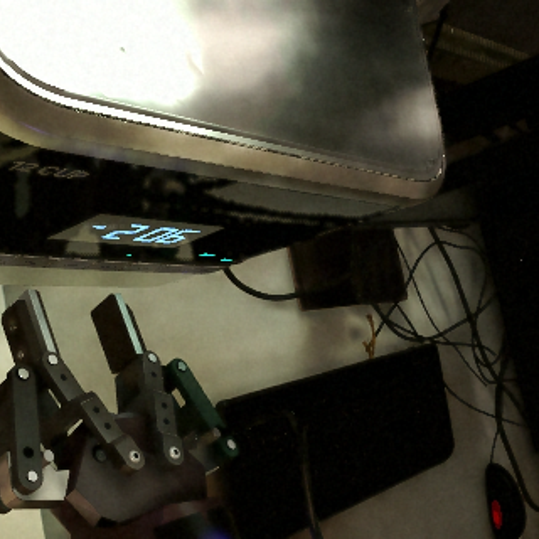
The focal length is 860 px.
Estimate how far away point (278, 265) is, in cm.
102.6
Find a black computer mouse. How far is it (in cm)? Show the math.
Position in the image: (506, 511)
Opposite edges: (486, 503), (521, 498)
Size in the image = √((521 − 486)² + (503 − 498)²) = 35 px
Real size ≈ 5.0 cm
Depth = focal length × real size / size in the image = 860 × 5.0 / 35 = 122.9 cm
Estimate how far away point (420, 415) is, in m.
1.129
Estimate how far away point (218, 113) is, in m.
0.214
